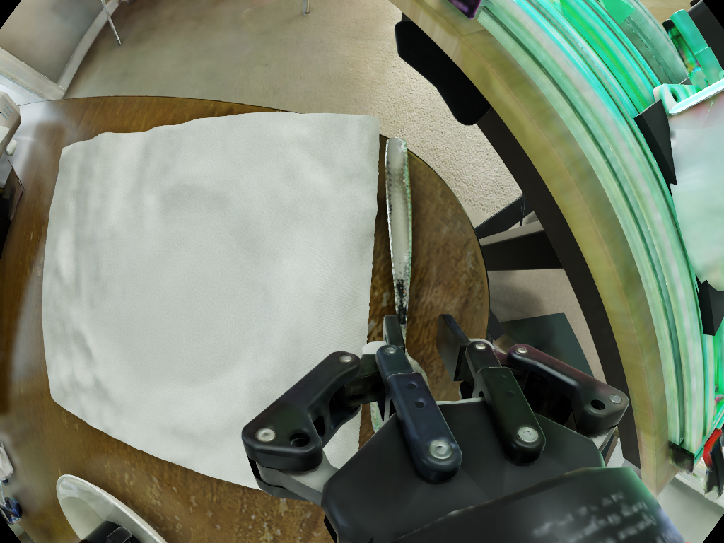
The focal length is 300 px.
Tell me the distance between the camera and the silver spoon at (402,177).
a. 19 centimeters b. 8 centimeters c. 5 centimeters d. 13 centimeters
a
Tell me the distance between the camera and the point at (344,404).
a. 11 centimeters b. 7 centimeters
a
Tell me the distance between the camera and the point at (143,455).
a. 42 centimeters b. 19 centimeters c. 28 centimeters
b
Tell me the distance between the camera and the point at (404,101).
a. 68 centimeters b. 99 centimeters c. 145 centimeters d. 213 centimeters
b
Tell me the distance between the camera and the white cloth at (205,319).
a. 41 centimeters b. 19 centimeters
b
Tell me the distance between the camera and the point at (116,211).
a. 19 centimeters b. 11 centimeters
a
